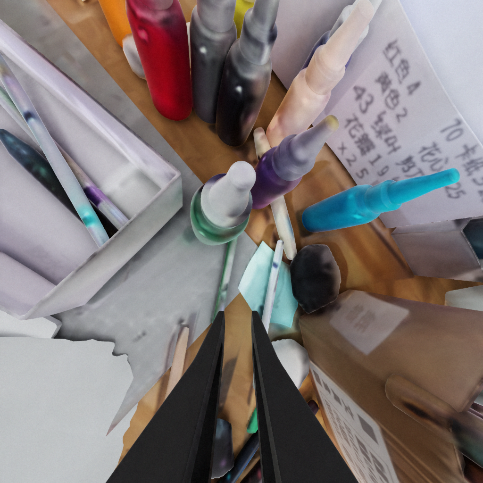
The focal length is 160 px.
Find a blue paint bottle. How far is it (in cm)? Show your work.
Location: (313, 218)
Edges: (301, 220), (365, 203)
Apparent size = sqrt((365 - 301)^2 + (220 - 203)^2) = 66 px
Actual size: about 6.3 cm
Depth = focal length * actual size / apparent size = 160 * 6.3 / 66 = 15.3 cm
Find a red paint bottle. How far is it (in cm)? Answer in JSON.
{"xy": [170, 97], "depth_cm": 13.0}
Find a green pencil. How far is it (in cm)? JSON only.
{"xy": [224, 291], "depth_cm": 14.7}
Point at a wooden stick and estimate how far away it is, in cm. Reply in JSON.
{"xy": [182, 341], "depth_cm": 14.2}
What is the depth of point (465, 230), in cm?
16.8
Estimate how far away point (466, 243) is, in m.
0.161
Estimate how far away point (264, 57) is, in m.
0.096
